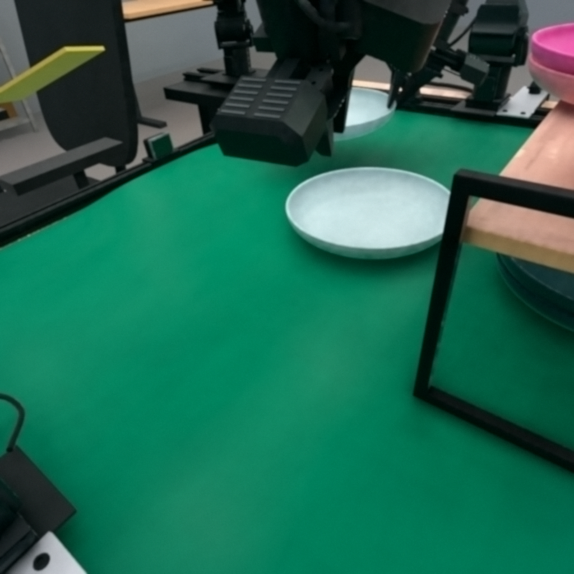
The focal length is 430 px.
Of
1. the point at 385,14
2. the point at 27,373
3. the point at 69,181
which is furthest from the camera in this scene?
the point at 69,181

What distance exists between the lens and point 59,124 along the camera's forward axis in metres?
1.31

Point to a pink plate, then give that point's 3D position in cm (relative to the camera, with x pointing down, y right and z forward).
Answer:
(565, 92), at (-15.9, 22.8, 35.4)

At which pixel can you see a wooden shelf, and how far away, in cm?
[542,203], 20.1 cm

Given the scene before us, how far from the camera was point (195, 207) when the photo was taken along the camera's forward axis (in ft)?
1.95

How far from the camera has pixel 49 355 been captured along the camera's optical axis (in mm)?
390

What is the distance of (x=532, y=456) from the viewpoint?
28.8cm

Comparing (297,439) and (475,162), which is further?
(475,162)

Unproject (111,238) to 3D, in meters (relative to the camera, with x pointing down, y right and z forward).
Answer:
(-0.061, -0.220, 0.545)

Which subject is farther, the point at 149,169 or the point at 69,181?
the point at 69,181

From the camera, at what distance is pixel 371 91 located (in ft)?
2.24

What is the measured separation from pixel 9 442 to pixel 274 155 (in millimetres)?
252

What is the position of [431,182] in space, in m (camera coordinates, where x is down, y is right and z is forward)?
(-0.131, 0.181, 0.542)

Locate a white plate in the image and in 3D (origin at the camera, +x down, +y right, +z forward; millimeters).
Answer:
(355, 206), at (-104, 88, 559)

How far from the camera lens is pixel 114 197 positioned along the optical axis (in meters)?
0.63

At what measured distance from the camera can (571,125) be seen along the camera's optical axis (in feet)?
1.14

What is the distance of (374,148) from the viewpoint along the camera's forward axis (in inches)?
28.46

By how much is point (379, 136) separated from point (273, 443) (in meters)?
0.62

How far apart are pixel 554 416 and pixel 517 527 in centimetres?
9.3

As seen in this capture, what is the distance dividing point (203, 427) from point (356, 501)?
120 mm
